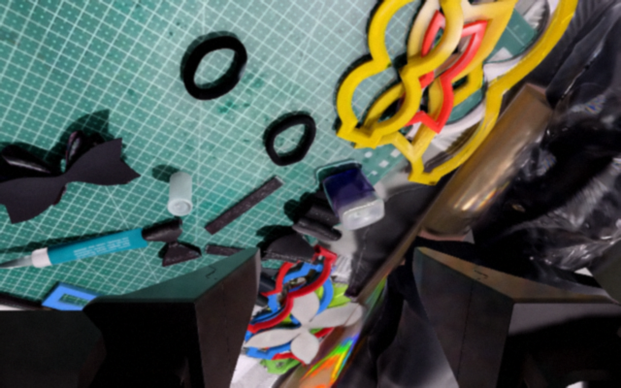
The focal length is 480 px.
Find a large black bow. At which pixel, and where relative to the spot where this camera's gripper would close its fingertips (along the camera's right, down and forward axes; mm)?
[29, 173], offset (-191, -38, 120)

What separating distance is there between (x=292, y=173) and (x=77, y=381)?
0.944 feet

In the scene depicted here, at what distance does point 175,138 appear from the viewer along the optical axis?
0.33 m

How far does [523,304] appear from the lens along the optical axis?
0.11m

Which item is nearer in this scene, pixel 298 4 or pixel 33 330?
pixel 33 330

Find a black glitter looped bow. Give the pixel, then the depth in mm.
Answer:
(320, 216), 396 mm

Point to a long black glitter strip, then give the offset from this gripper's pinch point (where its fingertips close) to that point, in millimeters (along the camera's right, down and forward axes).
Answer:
(223, 222), offset (-82, -1, 205)

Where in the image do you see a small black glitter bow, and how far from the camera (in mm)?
(179, 255), 402 mm

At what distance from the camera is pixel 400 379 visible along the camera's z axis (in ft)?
1.56

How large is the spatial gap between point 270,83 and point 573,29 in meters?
0.21

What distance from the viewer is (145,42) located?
10.86 inches

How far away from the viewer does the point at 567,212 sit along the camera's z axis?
33.1cm

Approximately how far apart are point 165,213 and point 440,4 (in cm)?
24.9

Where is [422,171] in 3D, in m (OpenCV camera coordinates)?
(0.092, -0.019, 0.390)

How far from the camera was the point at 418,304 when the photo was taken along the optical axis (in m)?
0.40

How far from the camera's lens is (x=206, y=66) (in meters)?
0.29

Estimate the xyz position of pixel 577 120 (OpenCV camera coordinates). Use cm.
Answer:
(18.1, -4.9, 32.2)

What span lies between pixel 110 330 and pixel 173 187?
9.08 inches

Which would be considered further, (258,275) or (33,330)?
(258,275)

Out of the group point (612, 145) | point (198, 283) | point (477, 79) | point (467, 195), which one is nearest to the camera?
point (198, 283)

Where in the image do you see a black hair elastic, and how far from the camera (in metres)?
(203, 95), 0.299 metres

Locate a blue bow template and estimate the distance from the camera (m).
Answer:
(281, 347), 0.545 m

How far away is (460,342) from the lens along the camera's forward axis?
0.14 metres
